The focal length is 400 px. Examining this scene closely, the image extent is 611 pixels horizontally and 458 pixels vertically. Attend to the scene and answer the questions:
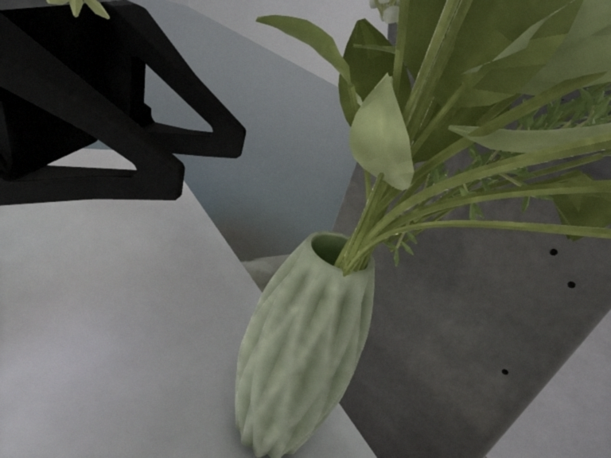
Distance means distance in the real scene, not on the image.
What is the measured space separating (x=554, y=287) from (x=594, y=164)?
0.246ft

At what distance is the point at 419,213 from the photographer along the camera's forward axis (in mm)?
132

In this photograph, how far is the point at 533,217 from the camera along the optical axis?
23.9 cm

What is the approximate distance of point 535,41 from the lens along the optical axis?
73 mm

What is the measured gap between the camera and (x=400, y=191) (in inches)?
5.30

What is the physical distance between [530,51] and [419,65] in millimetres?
28

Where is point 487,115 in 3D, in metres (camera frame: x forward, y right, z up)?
(0.131, 0.059, 0.037)

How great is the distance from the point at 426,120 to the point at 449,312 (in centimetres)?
18.6

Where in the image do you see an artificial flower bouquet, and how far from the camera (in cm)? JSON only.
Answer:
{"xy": [468, 40], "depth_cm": 8.5}

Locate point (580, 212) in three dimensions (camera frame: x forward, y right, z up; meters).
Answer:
(0.151, 0.103, 0.006)

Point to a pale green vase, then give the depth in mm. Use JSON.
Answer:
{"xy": [286, 369], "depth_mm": 174}

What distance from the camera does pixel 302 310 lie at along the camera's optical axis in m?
0.164

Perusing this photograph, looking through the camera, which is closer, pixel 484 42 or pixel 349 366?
pixel 484 42

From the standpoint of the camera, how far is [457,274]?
0.899 ft

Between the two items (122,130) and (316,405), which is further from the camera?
(316,405)

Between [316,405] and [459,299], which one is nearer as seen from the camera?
[316,405]

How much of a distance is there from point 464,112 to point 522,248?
5.84 inches

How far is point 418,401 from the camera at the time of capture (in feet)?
1.042

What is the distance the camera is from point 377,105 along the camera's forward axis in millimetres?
98
